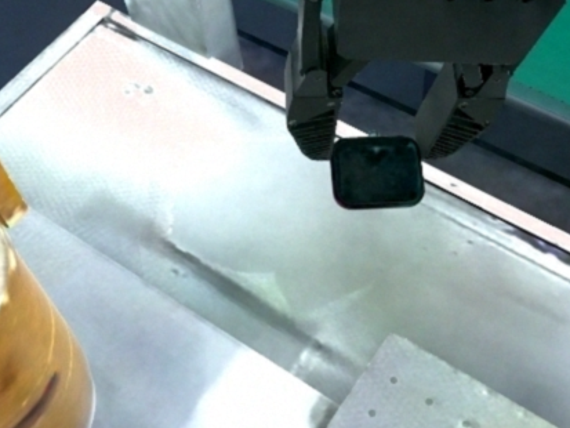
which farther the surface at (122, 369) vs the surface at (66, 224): the surface at (66, 224)
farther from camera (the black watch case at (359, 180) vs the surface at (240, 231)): the surface at (240, 231)
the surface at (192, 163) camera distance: 541 mm
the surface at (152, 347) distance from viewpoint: 442 mm
